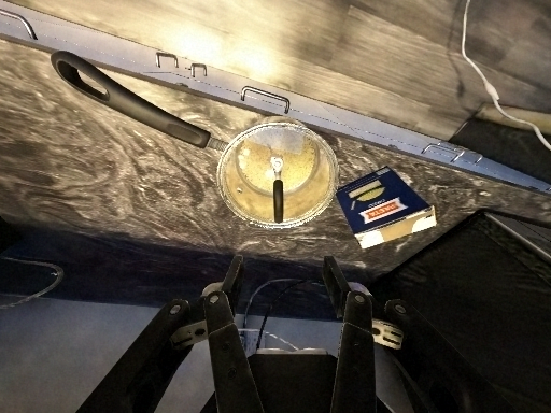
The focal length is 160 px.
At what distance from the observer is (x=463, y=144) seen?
1.049 metres

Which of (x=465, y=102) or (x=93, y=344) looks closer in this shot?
(x=93, y=344)

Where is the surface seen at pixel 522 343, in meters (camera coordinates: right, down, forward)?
(0.456, 0.254, 0.303)

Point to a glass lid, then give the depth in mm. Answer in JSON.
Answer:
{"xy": [260, 168], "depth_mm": 211}

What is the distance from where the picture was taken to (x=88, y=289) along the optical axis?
0.507 metres

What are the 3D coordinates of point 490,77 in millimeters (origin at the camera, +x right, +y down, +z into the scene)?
(1215, -728, 928)

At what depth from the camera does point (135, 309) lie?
51.5cm

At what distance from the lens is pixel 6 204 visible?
1.272 ft

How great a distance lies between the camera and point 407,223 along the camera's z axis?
0.247m

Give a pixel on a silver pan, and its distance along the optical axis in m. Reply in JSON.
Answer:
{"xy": [111, 98], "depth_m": 0.150}

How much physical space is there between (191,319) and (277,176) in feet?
0.524

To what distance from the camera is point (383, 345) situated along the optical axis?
89 millimetres

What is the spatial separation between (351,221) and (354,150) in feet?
0.438

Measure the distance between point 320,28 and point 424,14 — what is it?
48.8 cm

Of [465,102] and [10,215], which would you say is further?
[465,102]

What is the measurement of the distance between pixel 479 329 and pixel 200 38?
1.457 m

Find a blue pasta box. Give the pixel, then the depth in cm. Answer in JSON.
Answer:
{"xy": [361, 201], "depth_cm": 30.3}

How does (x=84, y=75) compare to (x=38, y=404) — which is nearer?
(x=84, y=75)

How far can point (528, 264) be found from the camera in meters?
0.314

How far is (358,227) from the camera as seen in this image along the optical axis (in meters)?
0.271
